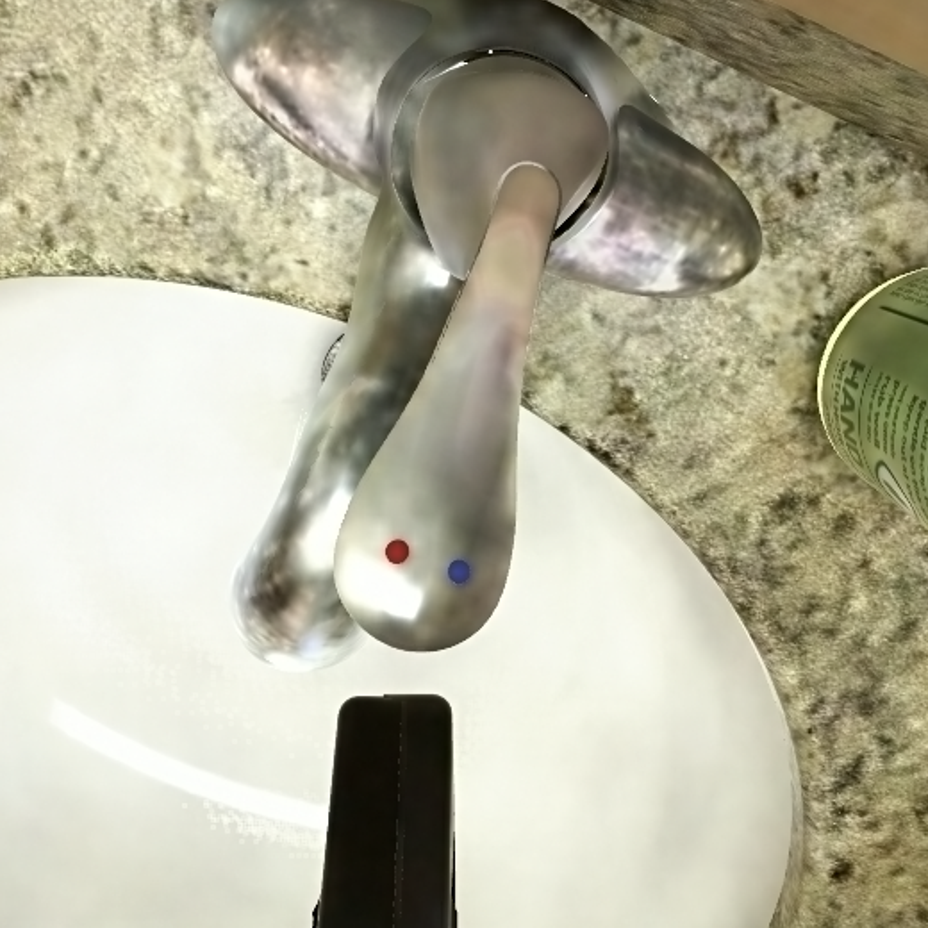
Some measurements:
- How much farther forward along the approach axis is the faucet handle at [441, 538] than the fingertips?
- 4.0 cm
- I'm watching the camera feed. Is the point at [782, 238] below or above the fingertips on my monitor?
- Above
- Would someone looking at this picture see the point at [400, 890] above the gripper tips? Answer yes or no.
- No
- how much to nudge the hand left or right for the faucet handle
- Right: 0.5 cm
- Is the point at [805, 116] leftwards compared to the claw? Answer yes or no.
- No
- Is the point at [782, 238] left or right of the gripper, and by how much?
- Right: 10.4 cm
